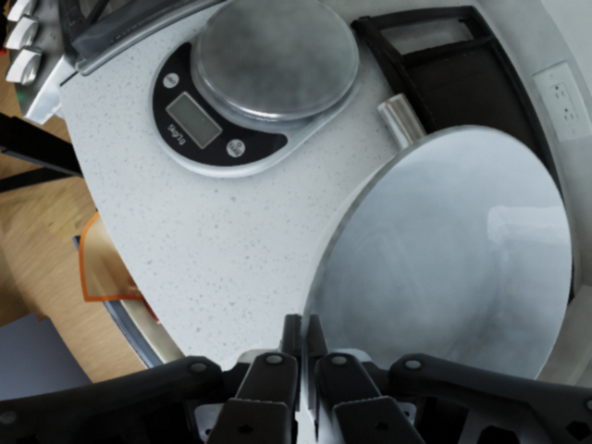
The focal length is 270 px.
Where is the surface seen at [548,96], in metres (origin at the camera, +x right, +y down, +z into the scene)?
(0.418, -0.207, 0.274)

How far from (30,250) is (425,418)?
1.690m

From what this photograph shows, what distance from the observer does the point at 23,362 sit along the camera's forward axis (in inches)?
25.16

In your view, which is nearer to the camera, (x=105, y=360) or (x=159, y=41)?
(x=159, y=41)

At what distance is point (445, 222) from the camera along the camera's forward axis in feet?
0.537

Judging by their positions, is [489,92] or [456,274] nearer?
[456,274]

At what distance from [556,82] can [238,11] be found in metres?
0.470

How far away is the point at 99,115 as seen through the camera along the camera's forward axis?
20.9 centimetres

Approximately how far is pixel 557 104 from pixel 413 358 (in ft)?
1.642

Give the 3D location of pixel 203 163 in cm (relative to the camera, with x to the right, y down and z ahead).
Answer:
(-7.4, -4.7, 20.6)

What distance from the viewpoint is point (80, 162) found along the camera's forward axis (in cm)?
20.7

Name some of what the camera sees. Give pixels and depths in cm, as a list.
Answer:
- small steel cylinder [394, 106]: 22.5 cm
- range knob [30, 74]: 16.5 cm
- silver kitchen scale [261, 111]: 19.4 cm

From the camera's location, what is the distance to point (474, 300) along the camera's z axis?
169mm

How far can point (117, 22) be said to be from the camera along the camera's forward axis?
0.571 ft

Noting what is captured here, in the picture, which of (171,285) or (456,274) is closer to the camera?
(456,274)

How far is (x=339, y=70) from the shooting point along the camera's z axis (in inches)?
7.98

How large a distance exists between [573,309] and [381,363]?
52.5 cm

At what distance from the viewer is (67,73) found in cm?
19.4
